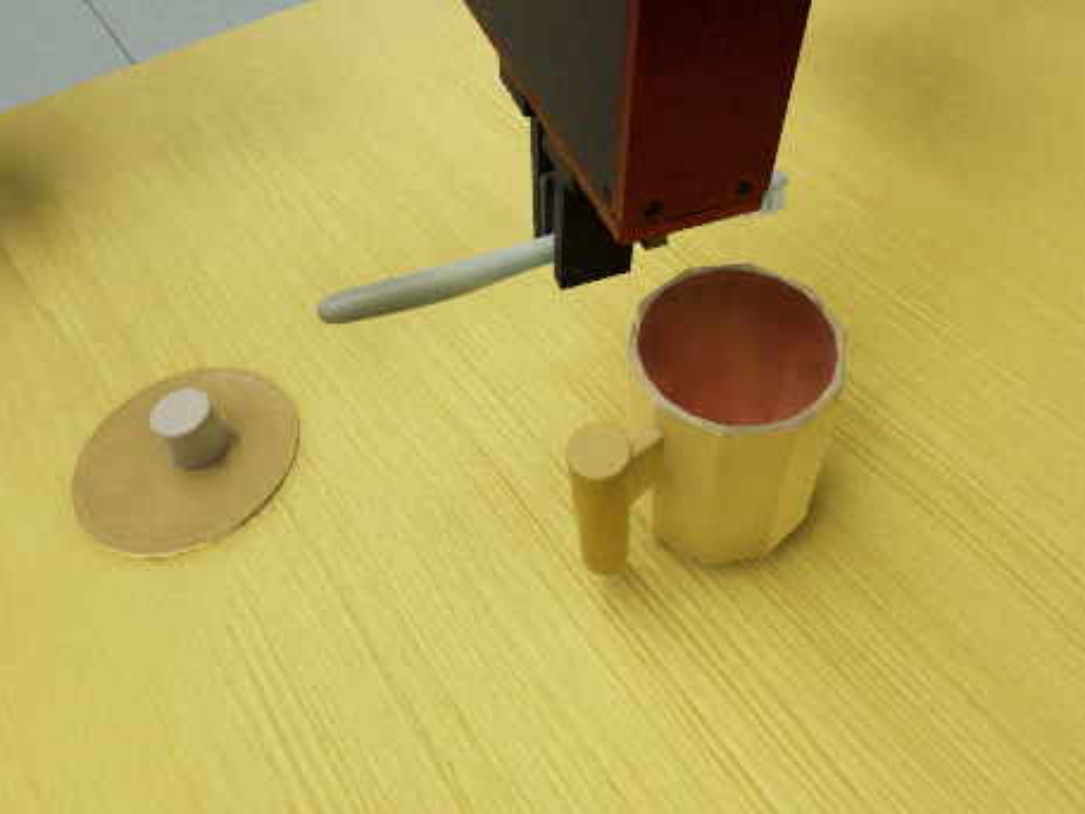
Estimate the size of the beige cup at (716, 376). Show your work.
Physical span ~ 12.1 cm
Endpoints: (667, 542), (750, 264)
Apparent span = sqrt((750 - 667)**2 + (542 - 264)**2) = 290 px
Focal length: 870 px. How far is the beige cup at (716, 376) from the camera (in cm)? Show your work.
Depth = focal length * physical span / apparent span = 870 * 12.1 / 290 = 36.3 cm
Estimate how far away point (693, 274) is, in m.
0.339
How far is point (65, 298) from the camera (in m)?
0.470
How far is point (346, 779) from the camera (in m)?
0.312
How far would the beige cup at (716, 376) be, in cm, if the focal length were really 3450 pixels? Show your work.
Depth = focal length * physical span / apparent span = 3450 * 12.1 / 290 = 143.9 cm
